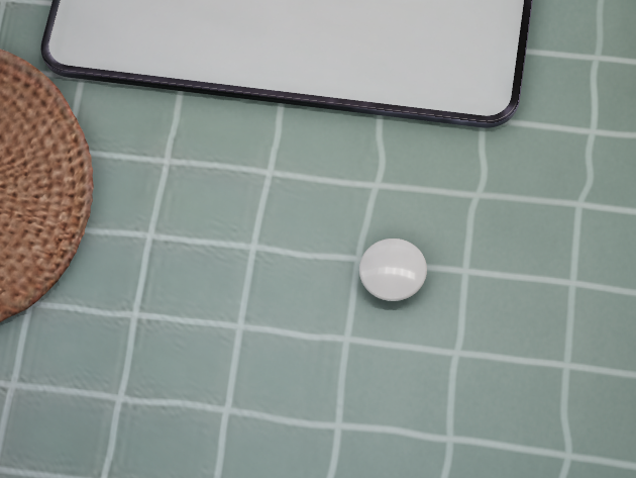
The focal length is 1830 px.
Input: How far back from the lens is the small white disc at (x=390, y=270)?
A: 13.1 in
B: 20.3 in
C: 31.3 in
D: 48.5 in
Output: C
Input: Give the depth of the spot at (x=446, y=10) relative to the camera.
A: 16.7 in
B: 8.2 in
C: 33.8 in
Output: C
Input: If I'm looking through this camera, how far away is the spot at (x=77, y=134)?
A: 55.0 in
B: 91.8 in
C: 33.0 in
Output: C
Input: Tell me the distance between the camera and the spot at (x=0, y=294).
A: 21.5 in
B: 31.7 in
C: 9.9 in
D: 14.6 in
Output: B
